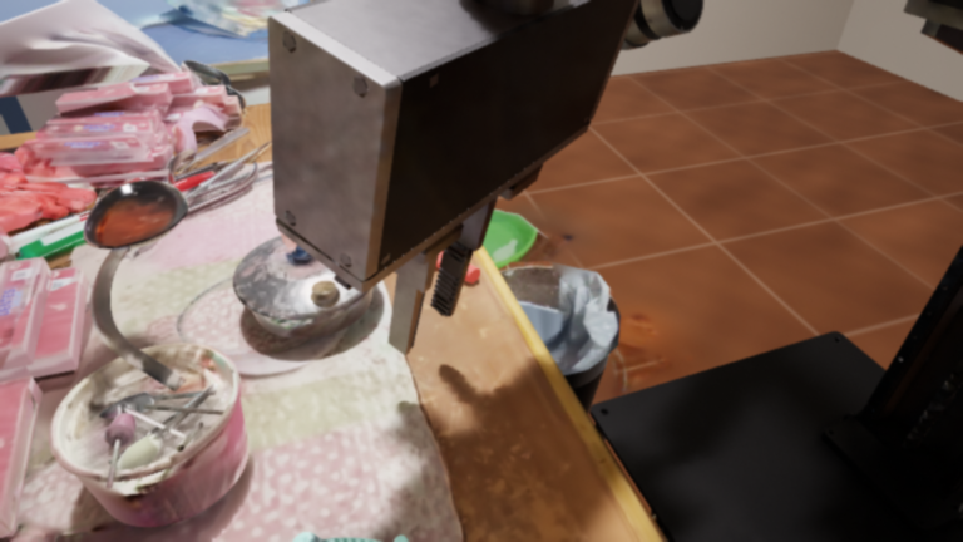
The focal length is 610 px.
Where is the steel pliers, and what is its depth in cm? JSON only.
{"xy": [232, 192], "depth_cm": 50.3}
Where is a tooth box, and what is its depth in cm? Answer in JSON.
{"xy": [77, 128], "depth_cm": 52.0}
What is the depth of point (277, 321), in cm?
36.3
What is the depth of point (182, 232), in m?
0.468
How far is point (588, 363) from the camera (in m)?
1.046
